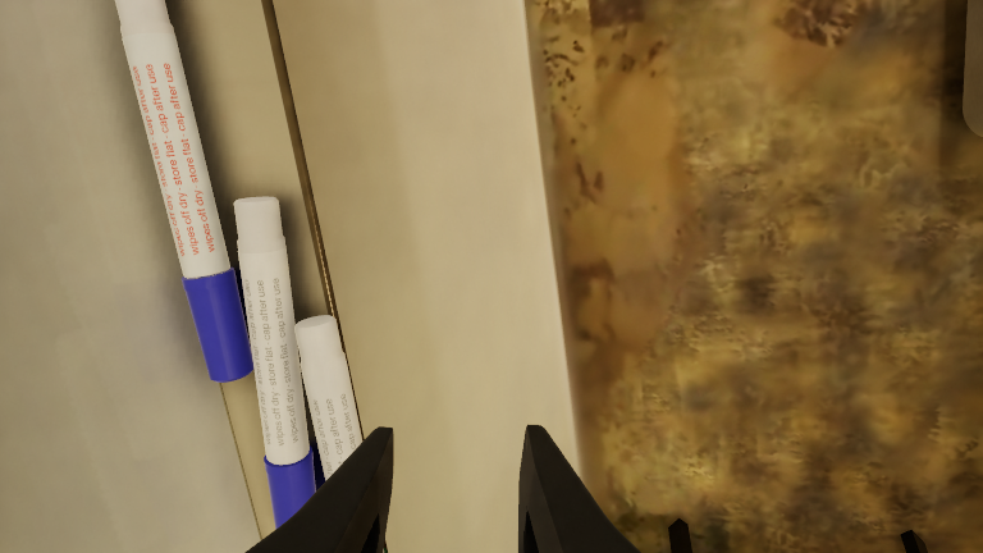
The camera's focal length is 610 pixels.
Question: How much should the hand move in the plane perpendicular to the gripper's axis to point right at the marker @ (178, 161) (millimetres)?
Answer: left by 99 / up by 20

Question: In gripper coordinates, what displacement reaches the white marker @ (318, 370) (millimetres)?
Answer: left by 54 / down by 45 / forward by 83

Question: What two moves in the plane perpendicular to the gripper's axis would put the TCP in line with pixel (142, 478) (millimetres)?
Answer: left by 113 / down by 76

